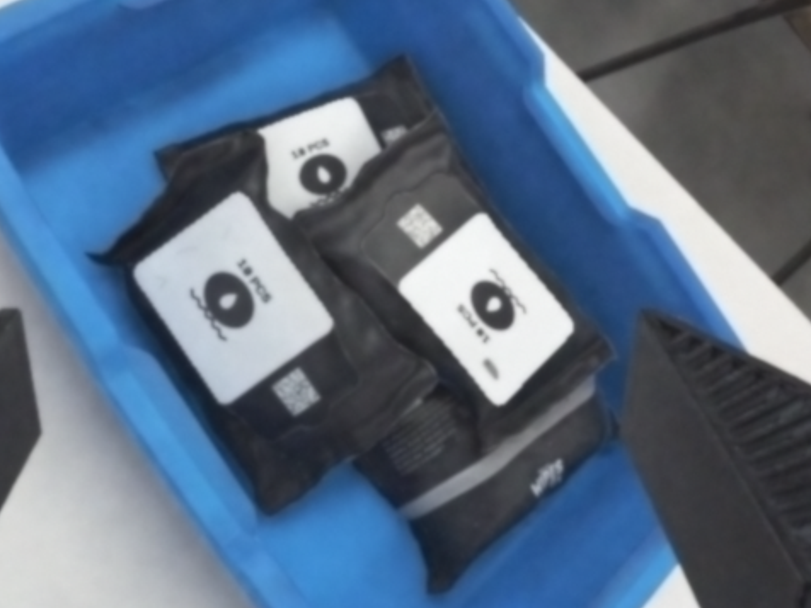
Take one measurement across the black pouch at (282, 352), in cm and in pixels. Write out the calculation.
True size ~ 13.2 cm
Edge pixels: (163, 189), (358, 456)
Size in the image = sqrt((358 - 163)**2 + (456 - 189)**2) = 331 px
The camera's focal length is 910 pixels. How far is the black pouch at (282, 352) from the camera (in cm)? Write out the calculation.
Depth = focal length * true size / size in the image = 910 * 13.2 / 331 = 36.3 cm
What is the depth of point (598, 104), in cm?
53.1
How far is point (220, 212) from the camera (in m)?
0.35
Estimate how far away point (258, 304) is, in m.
0.35
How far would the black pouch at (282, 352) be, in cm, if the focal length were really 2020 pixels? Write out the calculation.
Depth = focal length * true size / size in the image = 2020 * 13.2 / 331 = 80.6 cm
